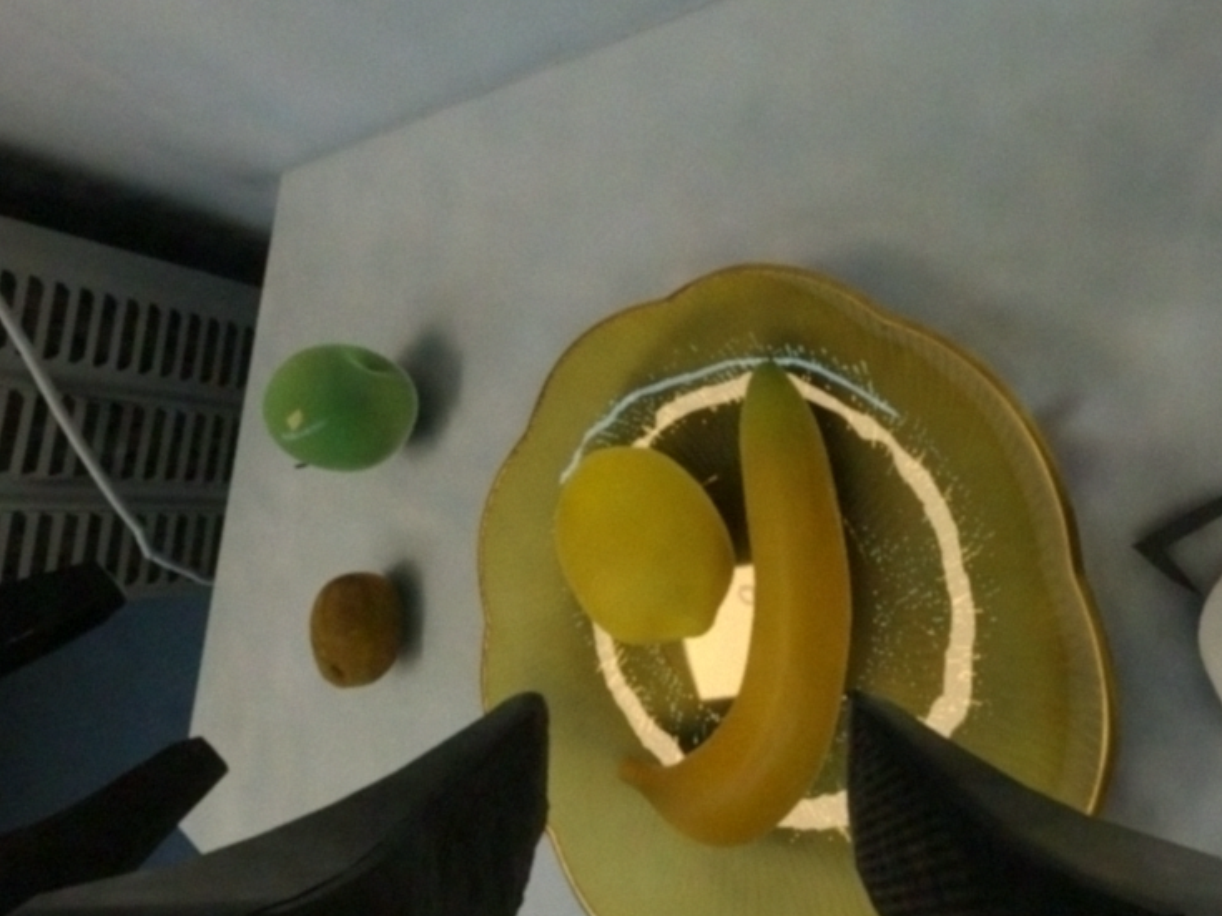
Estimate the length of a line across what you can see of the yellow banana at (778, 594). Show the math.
Actual size ≈ 14.5 cm
Edges: (695, 842), (826, 451)
Size in the image = sqrt((826 - 695)^2 + (842 - 451)^2) = 412 px
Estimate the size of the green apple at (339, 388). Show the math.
Actual size ≈ 7.5 cm
Edges: (339, 342), (339, 472)
Size in the image = 472 - 342 = 130 px
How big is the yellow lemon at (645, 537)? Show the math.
Actual size ≈ 7.4 cm
Edges: (645, 447), (645, 645)
Size in the image = 645 - 447 = 198 px
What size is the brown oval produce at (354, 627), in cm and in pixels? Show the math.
Actual size ≈ 6.5 cm
Edges: (354, 572), (354, 688)
Size in the image = 688 - 572 = 116 px
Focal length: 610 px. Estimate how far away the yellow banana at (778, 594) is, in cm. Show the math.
Depth = focal length * actual size / size in the image = 610 * 14.5 / 412 = 21.5 cm
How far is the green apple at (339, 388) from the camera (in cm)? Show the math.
Depth = focal length * actual size / size in the image = 610 * 7.5 / 130 = 35.2 cm
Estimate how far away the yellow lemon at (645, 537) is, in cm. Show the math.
Depth = focal length * actual size / size in the image = 610 * 7.4 / 198 = 22.8 cm
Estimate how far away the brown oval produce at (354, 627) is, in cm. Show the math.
Depth = focal length * actual size / size in the image = 610 * 6.5 / 116 = 34.2 cm
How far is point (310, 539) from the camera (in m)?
0.45
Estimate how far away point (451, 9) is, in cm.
32.7
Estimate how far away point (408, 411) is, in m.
0.36
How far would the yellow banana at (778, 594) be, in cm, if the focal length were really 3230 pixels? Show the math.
Depth = focal length * actual size / size in the image = 3230 * 14.5 / 412 = 113.7 cm
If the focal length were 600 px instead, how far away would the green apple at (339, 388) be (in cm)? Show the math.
Depth = focal length * actual size / size in the image = 600 * 7.5 / 130 = 34.6 cm
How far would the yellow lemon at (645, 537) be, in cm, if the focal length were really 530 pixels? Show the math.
Depth = focal length * actual size / size in the image = 530 * 7.4 / 198 = 19.8 cm
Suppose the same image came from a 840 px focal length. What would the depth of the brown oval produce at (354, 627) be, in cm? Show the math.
Depth = focal length * actual size / size in the image = 840 * 6.5 / 116 = 47.1 cm
